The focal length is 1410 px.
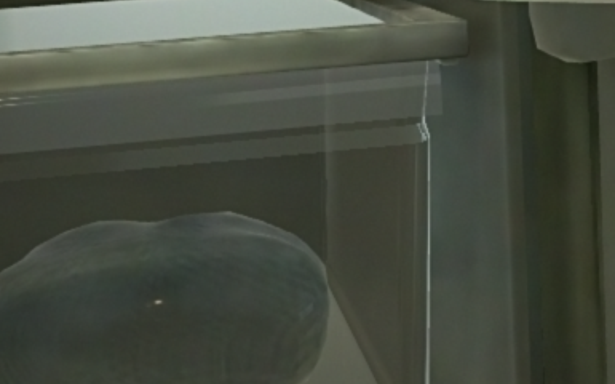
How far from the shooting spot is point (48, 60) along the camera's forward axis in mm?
621

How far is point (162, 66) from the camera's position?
62.8 centimetres

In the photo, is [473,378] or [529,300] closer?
[529,300]

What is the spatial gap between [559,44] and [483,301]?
0.264m

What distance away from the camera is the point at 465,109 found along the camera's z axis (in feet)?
2.266

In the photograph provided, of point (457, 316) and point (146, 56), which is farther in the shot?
point (457, 316)

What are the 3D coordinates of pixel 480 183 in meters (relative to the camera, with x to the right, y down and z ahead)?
(0.082, -0.004, 0.674)

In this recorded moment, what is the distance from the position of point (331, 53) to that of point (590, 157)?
17.5 cm

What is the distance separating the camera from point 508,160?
1.951 feet

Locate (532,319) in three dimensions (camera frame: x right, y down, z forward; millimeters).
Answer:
(95, 54, 599)

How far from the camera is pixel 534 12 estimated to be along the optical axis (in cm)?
44.9

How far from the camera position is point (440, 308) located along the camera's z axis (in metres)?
0.803

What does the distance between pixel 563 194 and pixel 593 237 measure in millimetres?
19

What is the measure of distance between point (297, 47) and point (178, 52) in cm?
5.4

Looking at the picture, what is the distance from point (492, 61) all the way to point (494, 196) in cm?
6.3

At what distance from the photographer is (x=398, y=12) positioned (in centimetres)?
71.0

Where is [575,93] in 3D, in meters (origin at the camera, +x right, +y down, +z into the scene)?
(0.093, -0.034, 0.491)

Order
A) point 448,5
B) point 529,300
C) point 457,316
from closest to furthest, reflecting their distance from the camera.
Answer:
point 529,300 < point 448,5 < point 457,316

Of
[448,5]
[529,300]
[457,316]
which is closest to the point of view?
[529,300]

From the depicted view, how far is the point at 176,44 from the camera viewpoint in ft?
2.057

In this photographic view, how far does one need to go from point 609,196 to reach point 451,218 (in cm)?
26.2

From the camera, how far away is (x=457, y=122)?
712 mm
